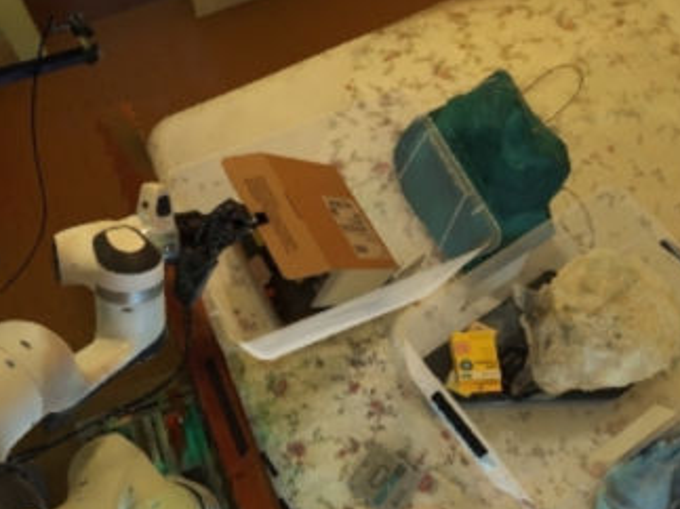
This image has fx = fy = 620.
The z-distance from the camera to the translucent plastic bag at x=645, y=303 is 3.8 ft.
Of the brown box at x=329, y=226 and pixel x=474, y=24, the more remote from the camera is pixel x=474, y=24.
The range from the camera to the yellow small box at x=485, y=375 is 3.9 ft.
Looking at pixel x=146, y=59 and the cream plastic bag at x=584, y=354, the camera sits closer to the cream plastic bag at x=584, y=354.
